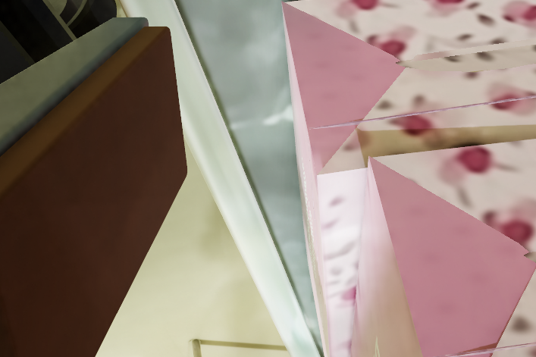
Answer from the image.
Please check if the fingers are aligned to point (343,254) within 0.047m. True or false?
false
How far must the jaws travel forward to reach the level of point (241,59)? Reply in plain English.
Counting only the direction the gripper points, point (241,59) is ahead of the jaw tips by 0.143m.
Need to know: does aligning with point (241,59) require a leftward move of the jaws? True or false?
true
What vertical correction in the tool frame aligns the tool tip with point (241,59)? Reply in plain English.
For the arm to point straight at point (241,59), its up/down shift in gripper coordinates is 0.034m down.
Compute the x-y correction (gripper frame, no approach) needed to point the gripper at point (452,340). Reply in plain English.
Along its own axes, the gripper should go toward point (452,340) by 0.018m to the right and 0.058m down.
